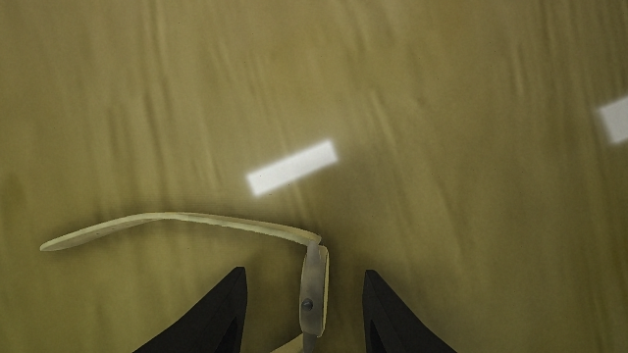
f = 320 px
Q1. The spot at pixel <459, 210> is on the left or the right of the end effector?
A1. Right.

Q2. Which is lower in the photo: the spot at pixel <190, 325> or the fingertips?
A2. The spot at pixel <190, 325>.

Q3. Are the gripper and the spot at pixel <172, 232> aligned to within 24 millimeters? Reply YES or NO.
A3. NO.

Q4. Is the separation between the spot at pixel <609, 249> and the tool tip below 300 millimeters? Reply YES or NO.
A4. YES.

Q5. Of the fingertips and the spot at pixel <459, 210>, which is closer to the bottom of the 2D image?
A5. The fingertips.

